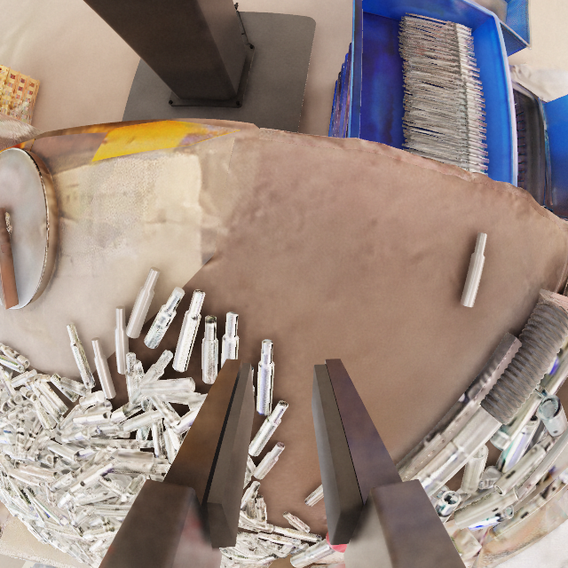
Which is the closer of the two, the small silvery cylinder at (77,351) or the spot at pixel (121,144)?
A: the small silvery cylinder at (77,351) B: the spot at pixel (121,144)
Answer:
B: the spot at pixel (121,144)
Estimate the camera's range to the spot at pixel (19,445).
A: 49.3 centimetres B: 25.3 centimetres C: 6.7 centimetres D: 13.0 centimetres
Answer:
D: 13.0 centimetres
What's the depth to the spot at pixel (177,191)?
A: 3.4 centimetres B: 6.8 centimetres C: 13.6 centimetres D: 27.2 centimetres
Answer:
C: 13.6 centimetres
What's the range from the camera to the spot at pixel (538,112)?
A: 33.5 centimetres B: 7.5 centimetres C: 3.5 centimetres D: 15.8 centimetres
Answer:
A: 33.5 centimetres
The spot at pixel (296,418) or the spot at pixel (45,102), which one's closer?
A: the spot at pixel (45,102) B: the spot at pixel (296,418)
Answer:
B: the spot at pixel (296,418)
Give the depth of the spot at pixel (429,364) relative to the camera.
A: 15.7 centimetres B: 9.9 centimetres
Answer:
A: 15.7 centimetres
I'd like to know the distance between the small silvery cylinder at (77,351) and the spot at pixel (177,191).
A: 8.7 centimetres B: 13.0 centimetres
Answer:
B: 13.0 centimetres
